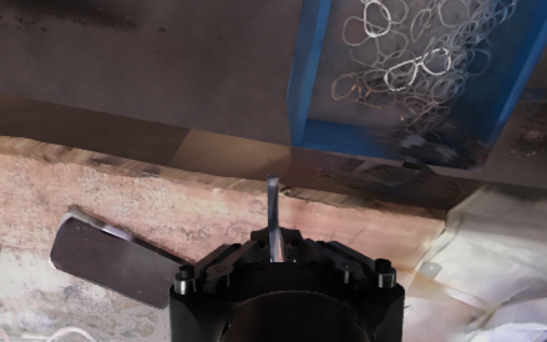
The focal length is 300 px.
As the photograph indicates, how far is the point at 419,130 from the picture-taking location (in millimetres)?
798

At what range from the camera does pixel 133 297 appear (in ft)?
1.03

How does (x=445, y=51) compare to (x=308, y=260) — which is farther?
(x=445, y=51)

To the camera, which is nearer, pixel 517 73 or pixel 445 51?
pixel 517 73

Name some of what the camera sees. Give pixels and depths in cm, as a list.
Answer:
- black phone (148, 282): 30.4 cm

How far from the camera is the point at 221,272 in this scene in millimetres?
117

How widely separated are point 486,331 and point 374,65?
536 millimetres

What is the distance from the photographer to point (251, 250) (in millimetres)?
144

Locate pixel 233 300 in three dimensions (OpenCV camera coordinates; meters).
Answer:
(-0.015, 0.047, 0.108)

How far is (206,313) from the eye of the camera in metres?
0.10

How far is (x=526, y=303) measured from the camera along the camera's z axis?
0.32 metres

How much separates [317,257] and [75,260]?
0.880ft

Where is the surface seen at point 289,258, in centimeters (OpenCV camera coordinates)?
(0.8, 4.8, 16.4)

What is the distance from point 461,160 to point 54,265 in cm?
76.2

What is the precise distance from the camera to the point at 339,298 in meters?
0.11

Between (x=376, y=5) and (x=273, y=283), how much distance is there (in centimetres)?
66.8

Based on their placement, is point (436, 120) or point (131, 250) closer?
point (131, 250)

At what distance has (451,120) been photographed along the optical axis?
2.517ft
